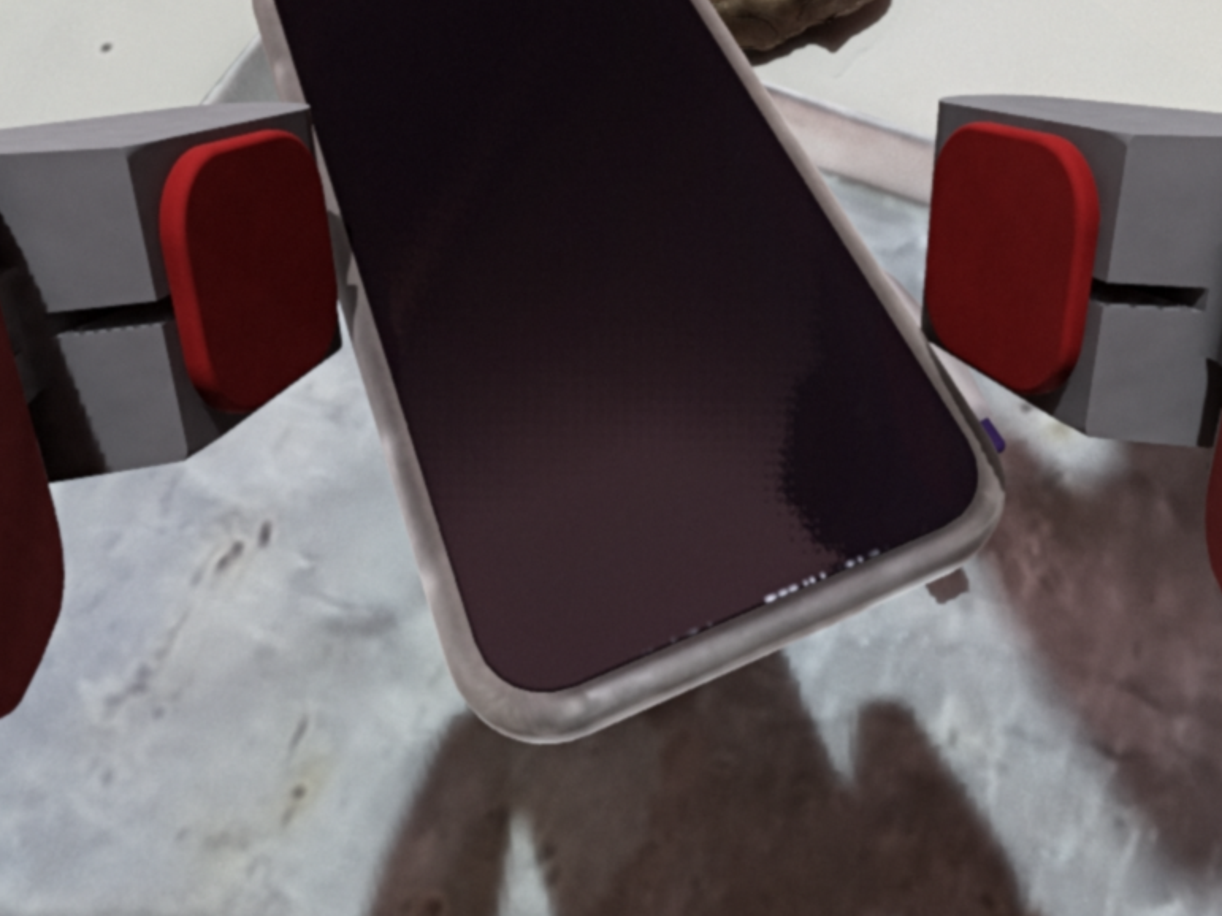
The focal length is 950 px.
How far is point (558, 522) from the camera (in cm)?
12.1
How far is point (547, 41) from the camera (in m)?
0.165
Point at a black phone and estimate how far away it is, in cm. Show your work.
Position in the image: (644, 412)
Edge pixels: (358, 365), (849, 220)
Size in the image = √((849 - 358)² + (365 - 220)²) = 512 px
True size ≈ 7.6 cm
Depth = focal length · true size / size in the image = 950 · 7.6 / 512 = 14.1 cm
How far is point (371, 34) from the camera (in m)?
0.165
